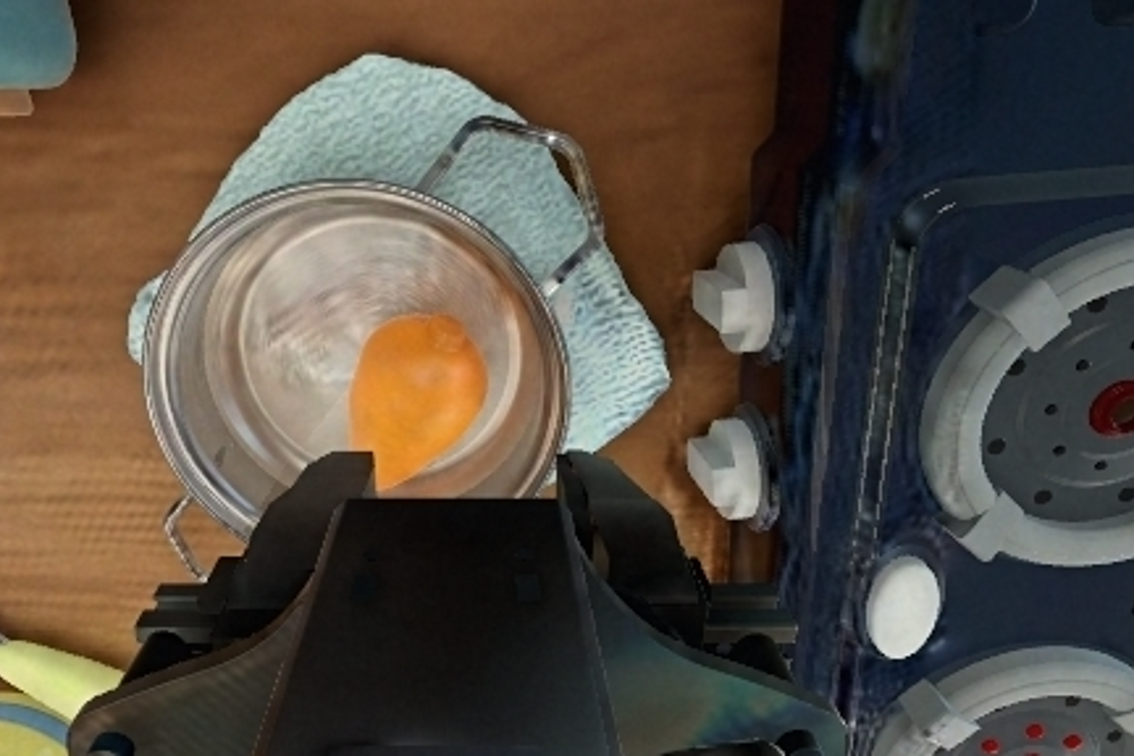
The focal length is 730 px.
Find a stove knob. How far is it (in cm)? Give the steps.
Location: (715, 458)
Endpoints: (717, 420), (731, 519)
Span in the image = √((731 − 717)² + (519 − 420)²) = 100 px
Actual span ≈ 2.7 cm
Depth = focal length × actual span ÷ span in the image = 730 × 2.7 ÷ 100 = 19.7 cm
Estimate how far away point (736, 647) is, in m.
0.113
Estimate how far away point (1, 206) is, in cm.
19.5
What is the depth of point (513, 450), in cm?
20.1
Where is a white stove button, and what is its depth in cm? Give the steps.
Location: (896, 591)
Endpoints: (866, 607), (937, 607)
Span in the image = 937 − 866 = 71 px
Actual span ≈ 1.7 cm
Depth = focal length × actual span ÷ span in the image = 730 × 1.7 ÷ 71 = 17.5 cm
